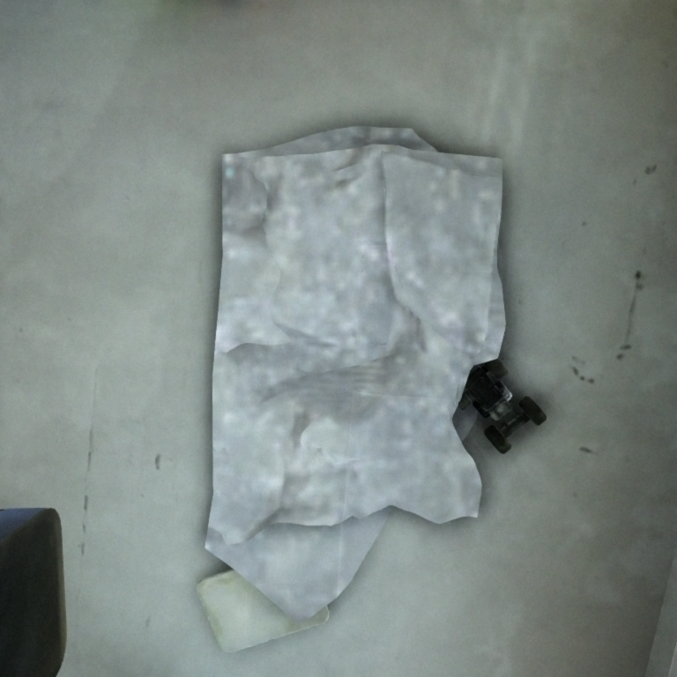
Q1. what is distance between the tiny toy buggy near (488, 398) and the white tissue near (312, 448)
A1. 7 centimeters

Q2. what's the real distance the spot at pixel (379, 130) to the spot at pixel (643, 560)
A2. 22 centimeters

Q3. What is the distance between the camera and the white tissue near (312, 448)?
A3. 27 centimeters

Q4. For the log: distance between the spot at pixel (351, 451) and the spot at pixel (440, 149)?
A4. 13 centimeters

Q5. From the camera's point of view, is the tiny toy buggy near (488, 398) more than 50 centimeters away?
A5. no

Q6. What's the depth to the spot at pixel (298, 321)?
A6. 26 centimeters

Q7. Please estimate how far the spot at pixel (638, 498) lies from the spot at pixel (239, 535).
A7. 17 centimeters

